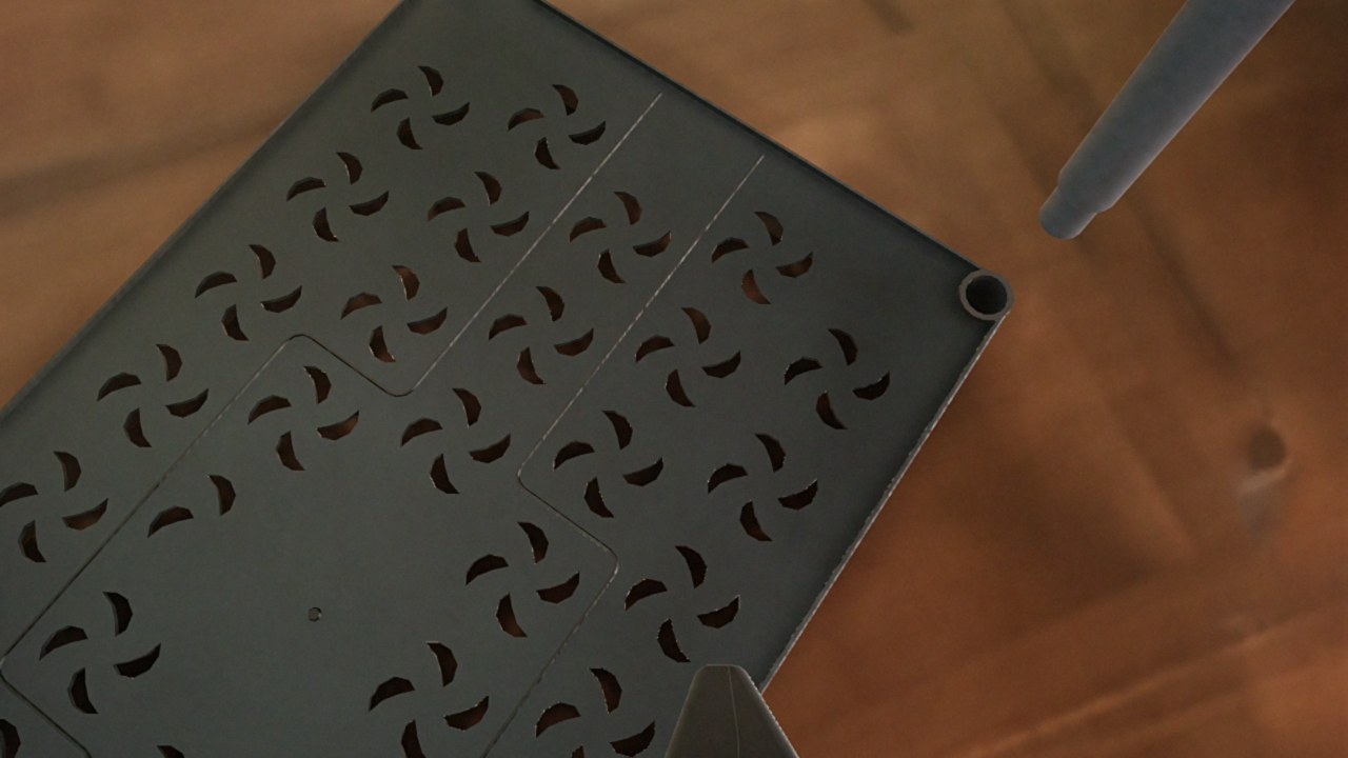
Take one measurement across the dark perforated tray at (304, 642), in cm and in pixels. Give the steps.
True span ≈ 22.2 cm
Edges: (133, 273), (768, 684)
Span in the image = √((768 - 133)² + (684 - 273)²) = 756 px
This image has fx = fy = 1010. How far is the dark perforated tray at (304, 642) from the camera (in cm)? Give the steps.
Depth = focal length × true span / span in the image = 1010 × 22.2 / 756 = 29.7 cm
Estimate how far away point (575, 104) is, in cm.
38.6
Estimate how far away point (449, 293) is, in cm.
30.4
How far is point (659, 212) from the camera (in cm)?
31.4
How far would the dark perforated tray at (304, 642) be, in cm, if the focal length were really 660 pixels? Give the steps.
Depth = focal length × true span / span in the image = 660 × 22.2 / 756 = 19.4 cm
